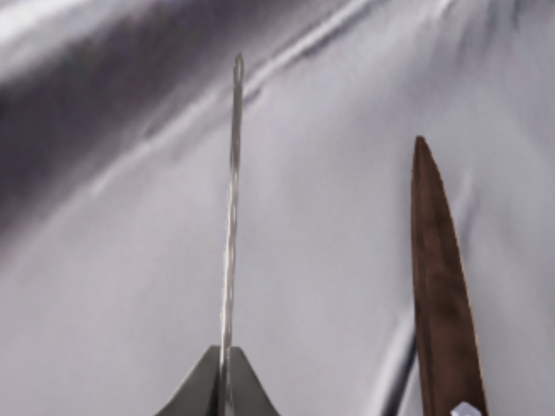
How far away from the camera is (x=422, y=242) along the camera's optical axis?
7.97 inches

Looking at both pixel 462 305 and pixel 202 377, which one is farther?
pixel 462 305

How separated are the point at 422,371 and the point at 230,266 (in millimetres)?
107

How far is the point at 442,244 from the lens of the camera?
0.20 metres

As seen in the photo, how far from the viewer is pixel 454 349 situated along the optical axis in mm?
186

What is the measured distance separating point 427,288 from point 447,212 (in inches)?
1.49

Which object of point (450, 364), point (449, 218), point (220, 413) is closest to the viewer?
point (220, 413)

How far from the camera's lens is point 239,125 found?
0.443 feet

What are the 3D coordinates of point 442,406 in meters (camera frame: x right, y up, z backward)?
(0.063, -0.076, -0.178)

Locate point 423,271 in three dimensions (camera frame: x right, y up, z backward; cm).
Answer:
(6.2, -2.7, -19.8)

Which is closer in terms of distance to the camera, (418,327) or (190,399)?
(190,399)

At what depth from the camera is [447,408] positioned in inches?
7.02

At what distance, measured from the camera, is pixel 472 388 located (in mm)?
183

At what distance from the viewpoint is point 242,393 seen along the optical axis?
0.08 meters

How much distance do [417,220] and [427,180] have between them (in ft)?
0.07

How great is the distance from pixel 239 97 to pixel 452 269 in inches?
4.83

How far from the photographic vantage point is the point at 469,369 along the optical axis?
18.6 centimetres

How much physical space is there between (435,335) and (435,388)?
2.0 cm

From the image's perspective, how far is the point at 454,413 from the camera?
6.85 inches

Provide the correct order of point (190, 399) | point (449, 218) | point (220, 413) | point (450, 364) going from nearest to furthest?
point (190, 399) < point (220, 413) < point (450, 364) < point (449, 218)

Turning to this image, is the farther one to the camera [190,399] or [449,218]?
[449,218]

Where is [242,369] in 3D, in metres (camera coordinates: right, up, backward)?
(-0.007, -0.034, -0.092)
